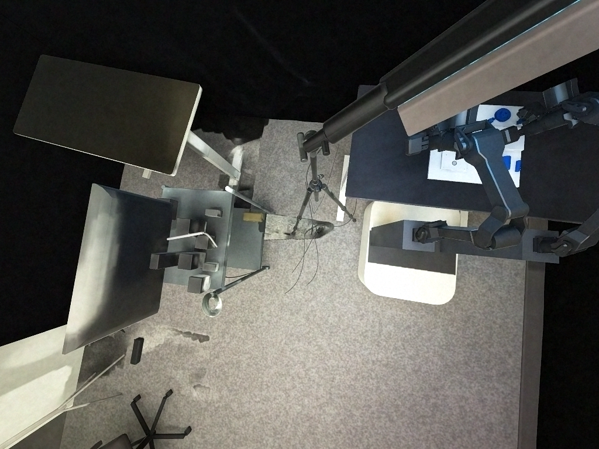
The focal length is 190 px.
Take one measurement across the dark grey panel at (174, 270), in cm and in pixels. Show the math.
Actual span ≈ 97.8 cm
Edge pixels: (77, 269), (259, 272)
Span in the image = √((259 − 77)² + (272 − 269)²) = 182 px
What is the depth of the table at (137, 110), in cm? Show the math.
Actual span ≈ 56.3 cm
Edge pixels: (127, 164), (144, 73)
Span in the image = √((144 − 127)² + (164 − 73)²) = 93 px
Depth = focal length × actual span / span in the image = 190 × 56.3 / 93 = 115.0 cm
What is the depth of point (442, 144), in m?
0.562
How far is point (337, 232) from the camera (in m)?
1.766
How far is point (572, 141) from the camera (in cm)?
83.0
